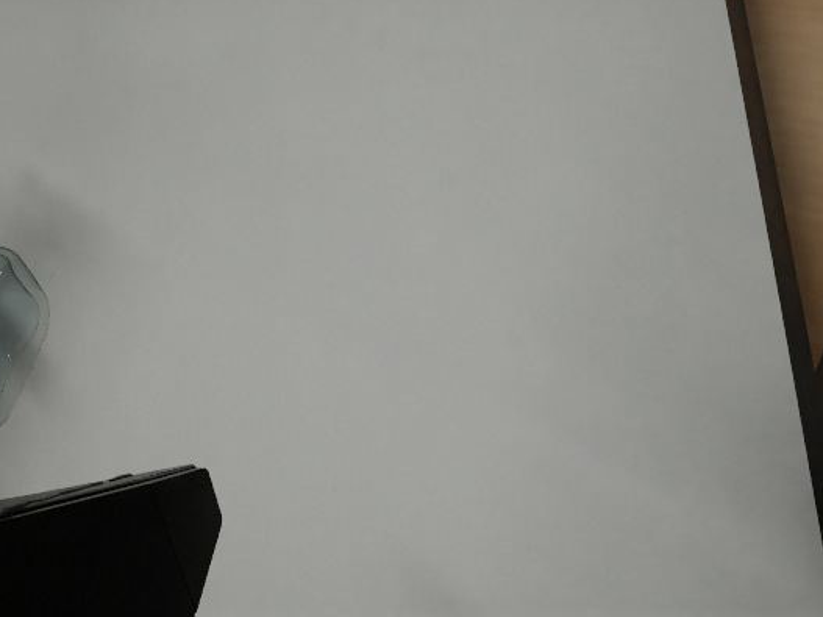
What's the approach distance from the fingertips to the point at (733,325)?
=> 0.056 meters from the fingertips.
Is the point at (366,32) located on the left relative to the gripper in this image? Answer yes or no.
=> yes
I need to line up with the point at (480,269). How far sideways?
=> 0.005 meters to the left, roughly.
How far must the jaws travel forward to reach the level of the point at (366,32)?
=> Looks like 0.183 meters.
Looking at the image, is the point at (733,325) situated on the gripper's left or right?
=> Right, I think.
